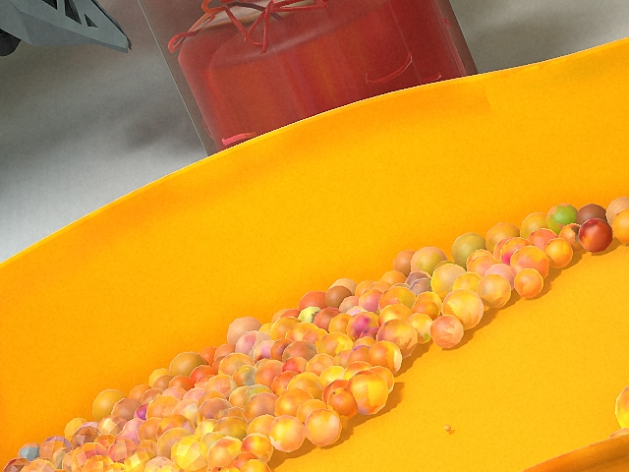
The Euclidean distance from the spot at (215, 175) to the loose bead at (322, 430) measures 10.0 centimeters.
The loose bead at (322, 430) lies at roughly 54.1 centimeters from the camera.
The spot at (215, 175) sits 61.8 centimeters from the camera.
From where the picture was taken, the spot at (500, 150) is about 60.4 centimeters away.
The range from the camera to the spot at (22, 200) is 86.6 centimeters.
